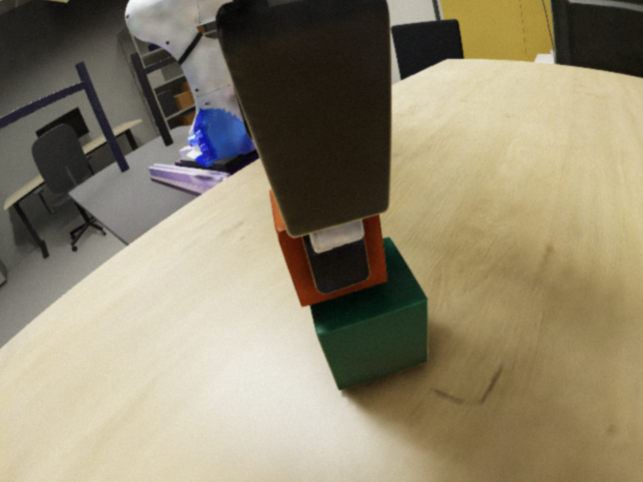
The distance from the camera to the surface at <388, 383> is 6 inches.
The photo places the surface at <386, 181> at a depth of 3 inches.
The 3D distance between the surface at <423, 278> and the surface at <313, 196> comes to 6 inches.
In this image, the depth of the surface at <313, 196> is roughly 3 inches.
The real-world distance between the surface at <386, 181> and the surface at <388, 383> is approximately 5 inches.
